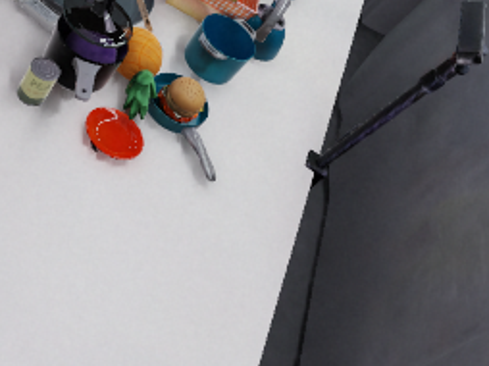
**What's the range from the camera to the orange plush toy at column 135, row 64 (centimeters)?**
That's 105.3 cm.

**Is the teal pot at column 231, row 37 small enough across to fit a 20 cm opening? Return a boolean.**
True

**What's the depth of the toy hamburger at column 185, row 101 in this frame (centimeters)?**
Approximately 106.4 cm.

